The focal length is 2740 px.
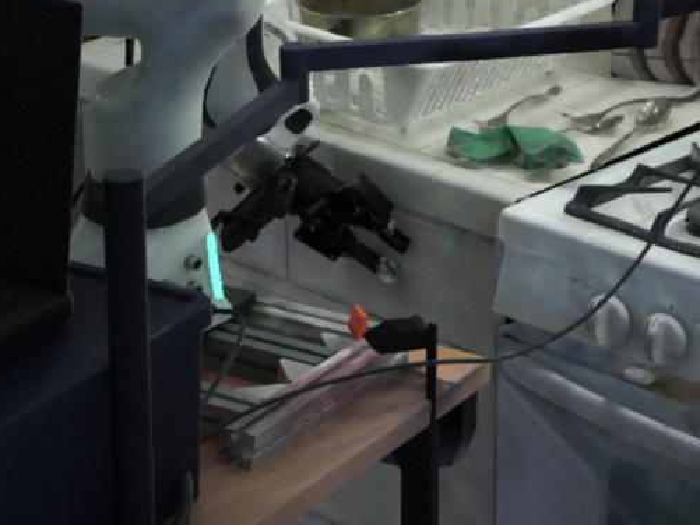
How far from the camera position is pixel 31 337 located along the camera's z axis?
2274 millimetres

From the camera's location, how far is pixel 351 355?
2.646 metres

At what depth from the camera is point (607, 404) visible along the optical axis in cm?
287.7

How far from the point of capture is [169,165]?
2.259 metres

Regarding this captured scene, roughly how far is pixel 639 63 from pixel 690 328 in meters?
0.608

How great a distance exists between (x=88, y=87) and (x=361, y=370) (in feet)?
3.244

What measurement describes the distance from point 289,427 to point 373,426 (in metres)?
0.083

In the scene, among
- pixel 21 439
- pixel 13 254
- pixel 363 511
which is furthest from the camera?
pixel 363 511

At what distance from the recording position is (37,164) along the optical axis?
229.0 centimetres

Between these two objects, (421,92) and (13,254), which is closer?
(13,254)

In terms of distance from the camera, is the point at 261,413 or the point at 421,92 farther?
the point at 421,92

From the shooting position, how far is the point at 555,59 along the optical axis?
11.037 feet

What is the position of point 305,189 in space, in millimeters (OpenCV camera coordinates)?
(-51, -83, 3115)

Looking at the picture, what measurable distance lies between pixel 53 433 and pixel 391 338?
0.494 meters

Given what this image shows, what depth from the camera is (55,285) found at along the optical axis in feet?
7.557

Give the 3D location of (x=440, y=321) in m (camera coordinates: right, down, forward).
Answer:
(0.105, 0.068, 3.166)

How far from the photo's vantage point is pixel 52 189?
228.7cm
